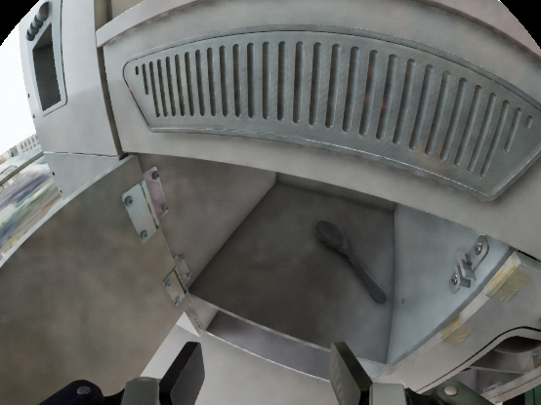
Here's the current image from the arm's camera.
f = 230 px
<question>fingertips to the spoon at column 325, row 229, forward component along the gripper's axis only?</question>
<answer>24.0 centimetres or so.</answer>
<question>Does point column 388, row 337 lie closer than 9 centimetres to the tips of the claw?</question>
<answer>no</answer>
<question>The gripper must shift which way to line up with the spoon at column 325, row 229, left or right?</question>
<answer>Should be right.</answer>
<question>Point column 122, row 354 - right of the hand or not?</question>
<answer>no</answer>
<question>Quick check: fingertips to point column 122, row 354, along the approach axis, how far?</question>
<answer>Point column 122, row 354 is 5.3 centimetres ahead.</answer>
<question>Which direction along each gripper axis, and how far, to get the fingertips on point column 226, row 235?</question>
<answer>The gripper should go 5.9 centimetres left, 4.5 centimetres up and 22.0 centimetres forward.</answer>
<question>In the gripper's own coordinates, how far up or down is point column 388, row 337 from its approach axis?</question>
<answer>It's 5.9 centimetres down in the gripper's frame.</answer>
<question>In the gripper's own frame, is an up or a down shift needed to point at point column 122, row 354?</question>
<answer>In the gripper's own frame, the vertical direction toward point column 122, row 354 is down.</answer>
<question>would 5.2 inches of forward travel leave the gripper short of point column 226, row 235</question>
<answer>yes</answer>
